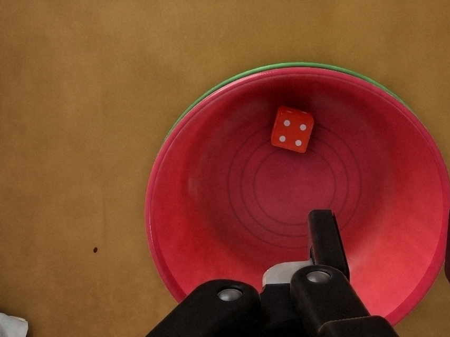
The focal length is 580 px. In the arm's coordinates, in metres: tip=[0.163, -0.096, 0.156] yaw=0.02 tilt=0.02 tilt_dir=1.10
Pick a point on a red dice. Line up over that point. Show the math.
Red dice: at (287, 121)
Spot straight below the gripper: (344, 147)
Error right in the image ≈ -0.026 m
Error up in the image ≈ 0.017 m
Image right, in the arm's axes = (cos(yaw), sin(yaw)) = (cos(0.02), sin(0.02)) = (1.000, 0.020)
Image up, in the arm's axes = (-sin(yaw), cos(yaw)) = (-0.020, 1.000)
Move = error right × image right + error up × image up = -0.026 × (1.000, 0.020) + 0.017 × (-0.020, 1.000) = (-0.026, 0.016) m
Target = tip + move = (0.163, -0.096) + (-0.026, 0.016) = (0.137, -0.080) m
Length of the move = √((-0.026)² + 0.016²) = 0.031 m
Lined up already (within 0.02 m)? 0.031 ≥ 0.02, so no
